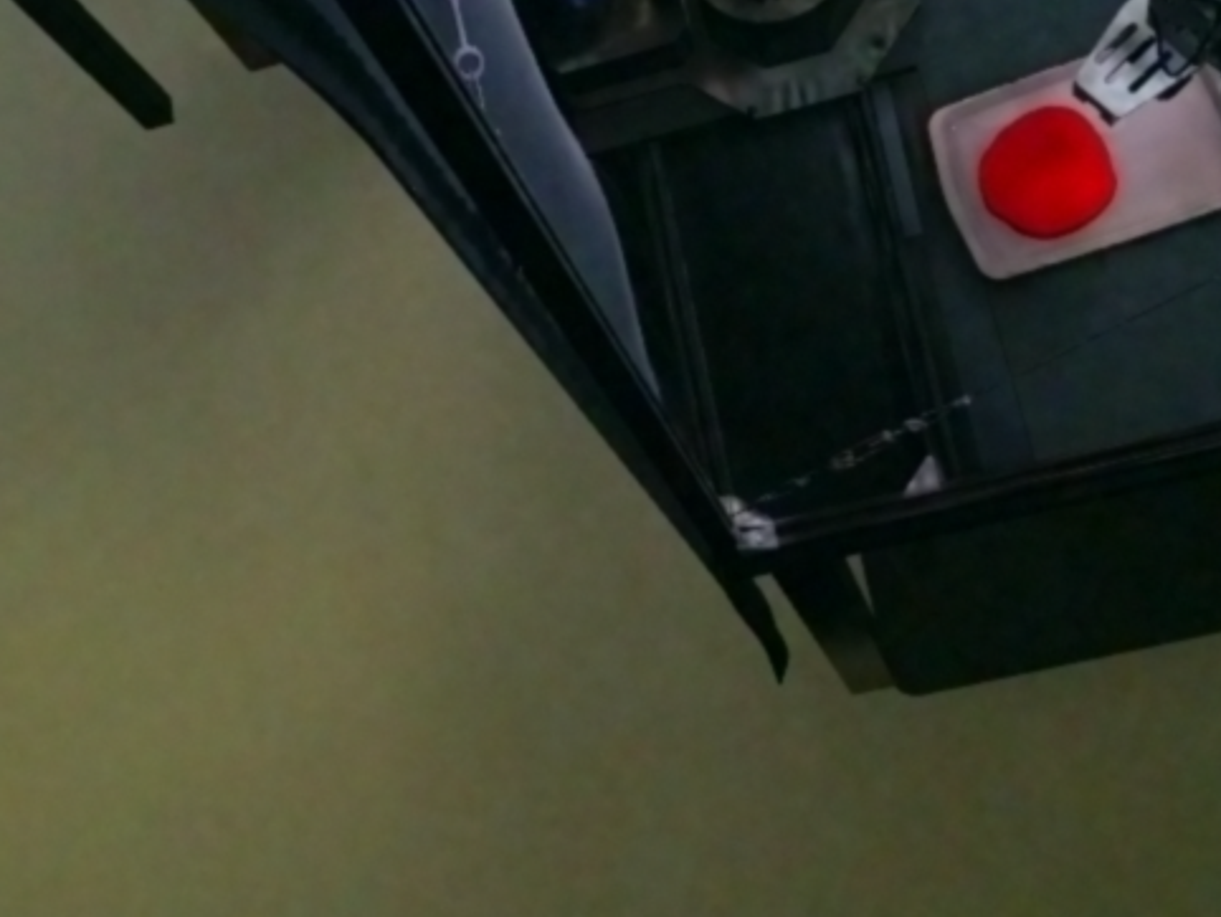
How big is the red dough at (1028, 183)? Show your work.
True size ≈ 10.1 cm
Edges: (985, 205), (1106, 144)
Size in pixels = √((1106 − 985)² + (205 − 144)²) = 136 px
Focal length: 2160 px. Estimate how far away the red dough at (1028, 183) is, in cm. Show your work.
Depth = focal length × true size ÷ size in pixels = 2160 × 10.1 ÷ 136 = 160.4 cm
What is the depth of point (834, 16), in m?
1.66
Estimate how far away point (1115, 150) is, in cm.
163.7
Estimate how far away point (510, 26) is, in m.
1.18
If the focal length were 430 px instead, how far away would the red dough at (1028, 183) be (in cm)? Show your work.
Depth = focal length × true size ÷ size in pixels = 430 × 10.1 ÷ 136 = 31.9 cm
